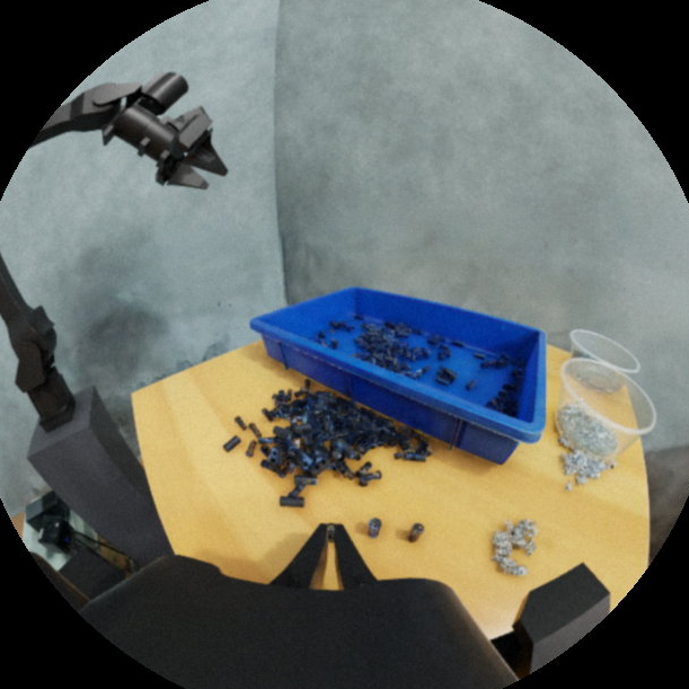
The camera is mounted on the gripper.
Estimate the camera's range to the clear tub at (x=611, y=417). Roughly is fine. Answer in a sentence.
Measured from the camera, the clear tub at (x=611, y=417) is 0.19m away.
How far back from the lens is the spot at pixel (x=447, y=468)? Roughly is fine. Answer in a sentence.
Along the camera's viewing axis, the spot at pixel (x=447, y=468) is 0.19m out.
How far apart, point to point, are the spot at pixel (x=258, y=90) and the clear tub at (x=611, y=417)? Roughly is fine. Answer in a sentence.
A string stretched from the spot at pixel (x=258, y=90) to the clear tub at (x=611, y=417) would measure 1.31m.
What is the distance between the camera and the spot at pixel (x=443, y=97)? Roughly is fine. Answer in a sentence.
The spot at pixel (x=443, y=97) sits 0.34m from the camera.
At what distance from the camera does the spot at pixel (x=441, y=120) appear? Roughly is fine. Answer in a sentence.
The distance from the camera to the spot at pixel (x=441, y=120) is 0.37m.
